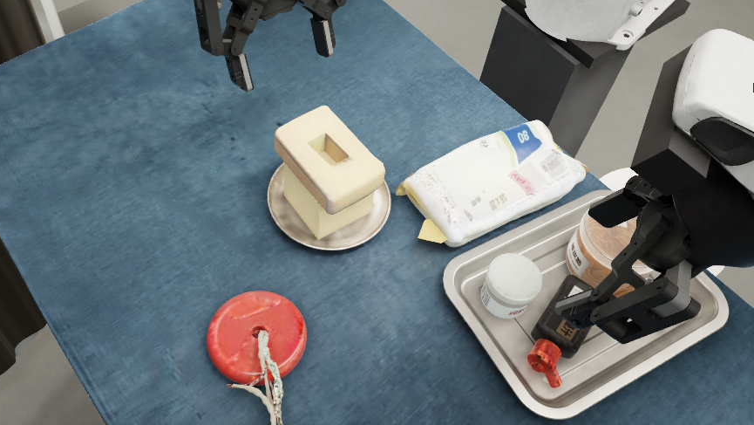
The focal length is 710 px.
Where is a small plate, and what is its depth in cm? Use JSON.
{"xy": [350, 232], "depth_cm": 78.0}
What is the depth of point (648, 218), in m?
0.461
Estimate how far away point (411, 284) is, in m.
0.746
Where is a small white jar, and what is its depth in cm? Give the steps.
Pixel: (494, 304)
Edges: (481, 291), (522, 313)
Size in pixels = sqrt((522 - 481)^2 + (313 - 291)^2) = 47 px
Actual size ≈ 4.5 cm
Distance from the camera = focal length * actual size / size in pixels = 710 * 4.5 / 47 = 68.0 cm
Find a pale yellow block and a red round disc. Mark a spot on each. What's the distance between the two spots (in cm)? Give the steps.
Pale yellow block: pixel (330, 181), depth ≈ 69.7 cm
Red round disc: pixel (241, 351), depth ≈ 67.8 cm
Gap in the image plane ≈ 18.3 cm
Depth gap = 69.7 - 67.8 = 1.9 cm
Total distance = sqrt(gap in the image plane^2 + depth gap^2) = sqrt(18.3^2 + 1.9^2) = 18.4 cm
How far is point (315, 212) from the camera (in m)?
0.737
